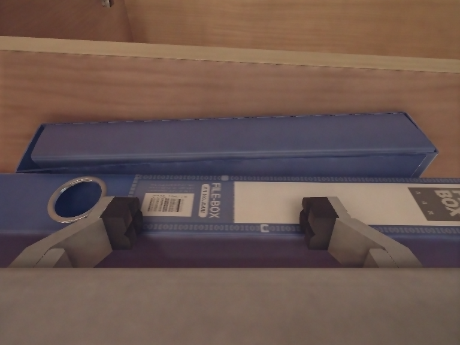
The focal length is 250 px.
Q1. What left-right shift would put the TCP in line with the blue folder at column 370, row 152 in cm?
A1. 7.8 centimetres right, more or less.

Q2. Work out how far the blue folder at column 370, row 152 is from the camera's viewpoint. In cm, please.
A2. Depth: 12.9 centimetres.

Q3. Up or down, and how much, to bring the fingers in line with the blue folder at column 370, row 152 in the wrist camera picture in cm?
A3. Roughly 1.8 centimetres up.

